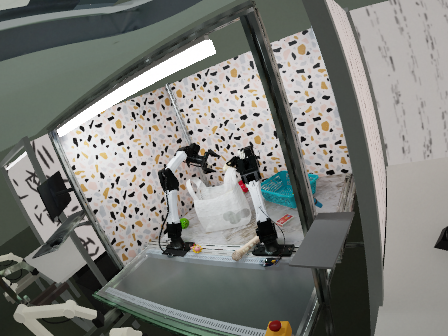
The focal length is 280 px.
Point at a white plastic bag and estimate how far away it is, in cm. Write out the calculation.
Location: (219, 207)
Opposite edges: (195, 209), (242, 192)
Span in the image = √((242 - 195)² + (209 - 192)²) = 50 px
Physical span ≈ 29.1 cm
Distance = focal length · physical span / span in the image = 280 · 29.1 / 50 = 163.0 cm
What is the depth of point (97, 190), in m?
1.543
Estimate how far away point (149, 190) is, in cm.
187.5
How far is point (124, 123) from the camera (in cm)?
178.0
